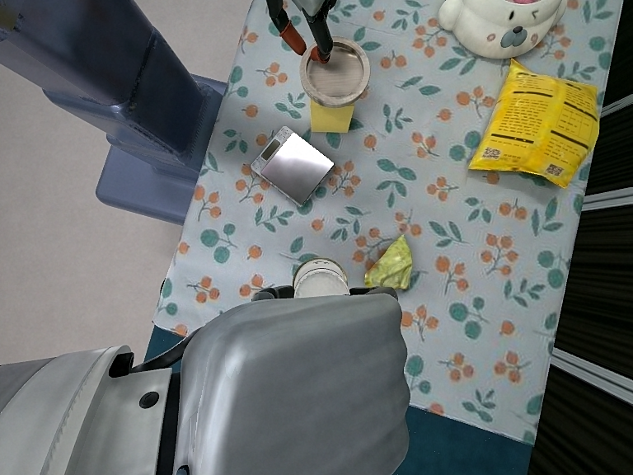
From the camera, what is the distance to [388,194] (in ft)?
1.198

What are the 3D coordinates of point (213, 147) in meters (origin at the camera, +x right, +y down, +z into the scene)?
(-0.199, -0.173, 0.372)

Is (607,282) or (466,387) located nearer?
(466,387)

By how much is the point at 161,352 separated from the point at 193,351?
410 millimetres

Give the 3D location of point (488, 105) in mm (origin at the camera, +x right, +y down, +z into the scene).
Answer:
(333, -256, 374)

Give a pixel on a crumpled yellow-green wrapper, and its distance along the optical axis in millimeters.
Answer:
(389, 275), 328 millimeters

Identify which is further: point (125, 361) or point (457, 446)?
point (457, 446)

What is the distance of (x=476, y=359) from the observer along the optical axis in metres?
0.348

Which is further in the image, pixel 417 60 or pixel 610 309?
pixel 610 309

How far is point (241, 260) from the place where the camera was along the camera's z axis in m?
0.359

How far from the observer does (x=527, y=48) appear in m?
0.366

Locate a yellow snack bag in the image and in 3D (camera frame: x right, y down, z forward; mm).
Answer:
[547, 120], at (394, -199, 329)

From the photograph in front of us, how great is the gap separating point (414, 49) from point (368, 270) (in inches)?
17.46

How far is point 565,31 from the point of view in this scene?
0.382m

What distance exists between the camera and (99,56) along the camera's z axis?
12.29 inches

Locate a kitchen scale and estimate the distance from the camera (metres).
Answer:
(282, 156), 0.352 metres

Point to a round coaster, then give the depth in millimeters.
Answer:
[352, 75], 286 millimeters

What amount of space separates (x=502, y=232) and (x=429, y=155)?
198mm

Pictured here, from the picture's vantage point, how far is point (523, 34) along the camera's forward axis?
1.129 ft

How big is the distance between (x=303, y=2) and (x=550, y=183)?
0.503m

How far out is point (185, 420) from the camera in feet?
0.180
